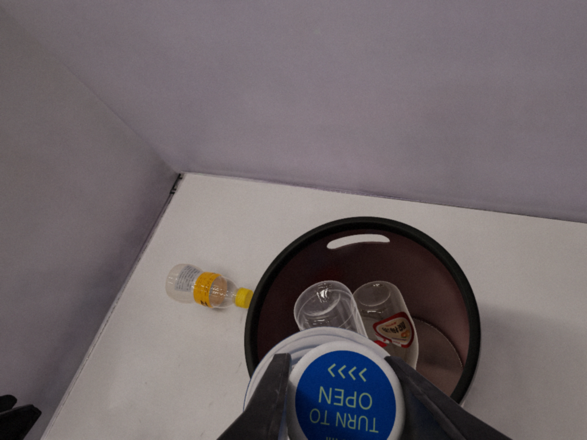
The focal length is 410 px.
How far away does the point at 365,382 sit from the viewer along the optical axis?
102mm

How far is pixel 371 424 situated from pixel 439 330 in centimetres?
49.0

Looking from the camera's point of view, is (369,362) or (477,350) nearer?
(369,362)

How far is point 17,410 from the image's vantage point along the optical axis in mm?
376

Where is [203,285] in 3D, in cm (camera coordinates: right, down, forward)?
(-14.6, 10.6, 66.3)

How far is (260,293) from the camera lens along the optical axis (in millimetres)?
387

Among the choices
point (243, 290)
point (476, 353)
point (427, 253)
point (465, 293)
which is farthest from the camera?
point (243, 290)

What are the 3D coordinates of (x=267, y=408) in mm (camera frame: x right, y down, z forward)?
(-5, 39, 84)

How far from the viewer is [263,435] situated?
0.241 feet

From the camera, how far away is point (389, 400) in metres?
0.100

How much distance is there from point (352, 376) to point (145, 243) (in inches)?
32.63

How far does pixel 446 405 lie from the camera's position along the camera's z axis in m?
0.087

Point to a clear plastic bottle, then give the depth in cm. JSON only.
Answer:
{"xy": [198, 282], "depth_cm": 66.8}

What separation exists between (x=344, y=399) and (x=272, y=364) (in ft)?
0.072

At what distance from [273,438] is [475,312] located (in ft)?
0.898

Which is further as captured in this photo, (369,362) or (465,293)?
(465,293)

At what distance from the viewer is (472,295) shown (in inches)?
12.29

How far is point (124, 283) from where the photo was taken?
0.830 meters
